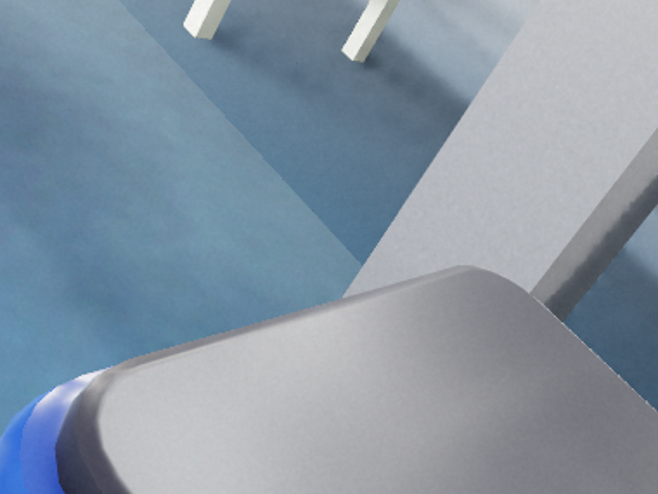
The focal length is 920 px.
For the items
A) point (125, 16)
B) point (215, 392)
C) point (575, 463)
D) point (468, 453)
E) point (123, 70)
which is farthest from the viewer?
point (125, 16)

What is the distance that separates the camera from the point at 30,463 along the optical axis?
244mm

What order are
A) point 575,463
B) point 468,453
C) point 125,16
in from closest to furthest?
point 468,453 → point 575,463 → point 125,16

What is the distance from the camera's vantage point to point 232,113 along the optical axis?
5.023 feet

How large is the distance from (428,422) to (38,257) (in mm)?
792

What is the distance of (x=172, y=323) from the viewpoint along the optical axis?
1046mm

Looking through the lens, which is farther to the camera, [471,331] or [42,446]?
[471,331]

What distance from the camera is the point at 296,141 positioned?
1.57m

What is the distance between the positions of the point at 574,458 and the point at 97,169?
3.184ft

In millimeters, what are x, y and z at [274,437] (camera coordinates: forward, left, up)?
(272, 15, -55)

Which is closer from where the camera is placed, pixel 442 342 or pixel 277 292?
pixel 442 342

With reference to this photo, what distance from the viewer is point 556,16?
69.4 centimetres

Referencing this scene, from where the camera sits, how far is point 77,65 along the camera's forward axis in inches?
55.13

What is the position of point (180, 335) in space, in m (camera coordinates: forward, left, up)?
(1.037, 0.159, -0.096)

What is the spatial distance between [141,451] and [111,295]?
0.81 m

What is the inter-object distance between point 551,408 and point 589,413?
23 mm

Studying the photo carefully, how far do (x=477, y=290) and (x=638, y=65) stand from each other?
13.08 inches

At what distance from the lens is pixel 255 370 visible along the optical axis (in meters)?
0.29

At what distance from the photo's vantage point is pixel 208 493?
9.62 inches

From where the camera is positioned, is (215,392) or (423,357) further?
(423,357)

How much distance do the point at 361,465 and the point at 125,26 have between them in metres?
1.42

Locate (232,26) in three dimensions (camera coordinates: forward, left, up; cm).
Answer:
(183.2, 18.5, 43.1)

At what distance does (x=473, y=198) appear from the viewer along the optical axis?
75.5 centimetres
